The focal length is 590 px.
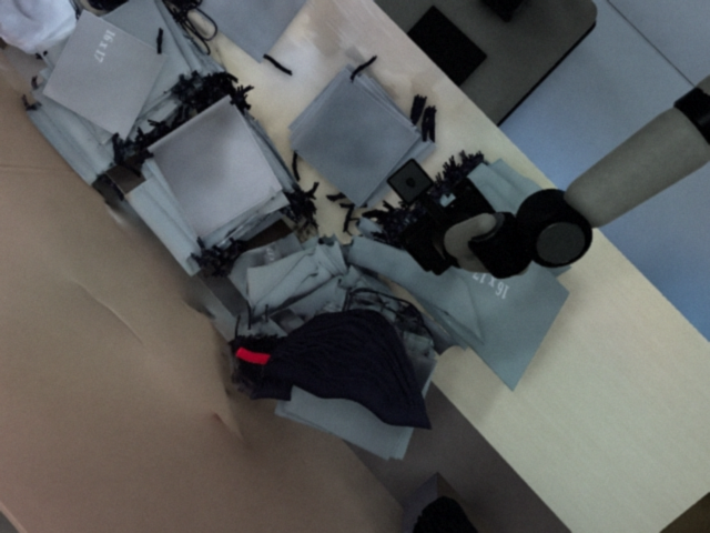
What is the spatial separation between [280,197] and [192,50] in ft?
1.051

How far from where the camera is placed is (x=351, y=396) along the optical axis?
76.7 cm

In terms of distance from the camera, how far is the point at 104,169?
103.0 cm

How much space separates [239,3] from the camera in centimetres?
107.1

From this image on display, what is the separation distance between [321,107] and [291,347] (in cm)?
47.3

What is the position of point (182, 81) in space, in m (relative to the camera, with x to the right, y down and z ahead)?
(-0.288, -0.309, 0.990)

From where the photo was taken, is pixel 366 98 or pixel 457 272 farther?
pixel 366 98

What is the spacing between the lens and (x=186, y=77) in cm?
99.4

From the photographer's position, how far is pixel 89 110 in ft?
3.315

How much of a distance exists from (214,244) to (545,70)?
1.067 m

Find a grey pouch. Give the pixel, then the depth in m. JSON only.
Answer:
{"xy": [214, 193], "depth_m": 0.940}

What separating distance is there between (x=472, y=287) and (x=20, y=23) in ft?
2.928

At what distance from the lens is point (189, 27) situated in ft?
3.552

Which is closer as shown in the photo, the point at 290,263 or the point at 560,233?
the point at 560,233

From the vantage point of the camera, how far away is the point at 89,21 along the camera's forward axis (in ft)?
3.294

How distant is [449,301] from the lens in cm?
90.5

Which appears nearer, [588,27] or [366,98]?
[366,98]

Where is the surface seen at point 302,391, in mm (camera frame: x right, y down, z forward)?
(-74, 175, 832)
